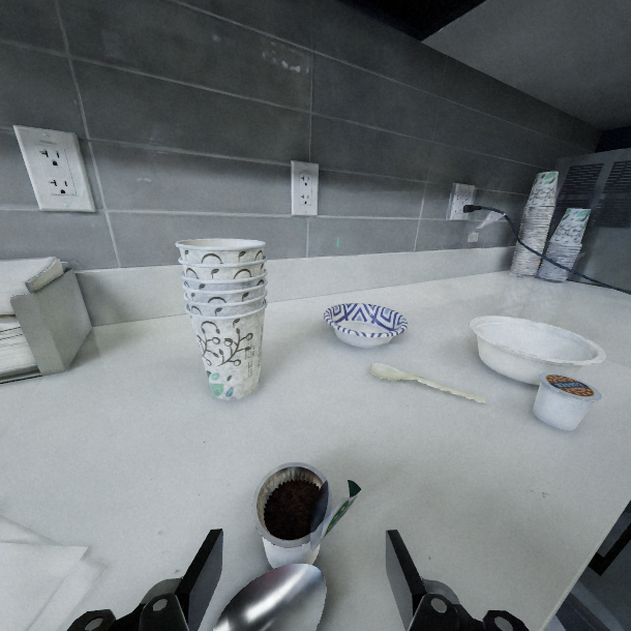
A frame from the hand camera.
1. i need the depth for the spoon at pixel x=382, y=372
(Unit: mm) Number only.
371
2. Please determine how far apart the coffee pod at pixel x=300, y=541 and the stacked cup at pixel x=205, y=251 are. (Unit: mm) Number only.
222
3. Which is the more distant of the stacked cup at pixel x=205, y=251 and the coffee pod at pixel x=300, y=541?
stacked cup
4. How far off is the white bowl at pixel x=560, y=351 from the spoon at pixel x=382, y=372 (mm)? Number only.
281
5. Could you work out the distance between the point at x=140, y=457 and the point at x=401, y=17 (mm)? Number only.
905
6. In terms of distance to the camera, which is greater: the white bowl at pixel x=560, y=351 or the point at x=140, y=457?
white bowl at pixel x=560, y=351
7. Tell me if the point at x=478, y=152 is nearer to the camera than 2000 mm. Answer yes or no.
Yes.
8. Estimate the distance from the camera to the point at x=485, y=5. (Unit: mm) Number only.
510
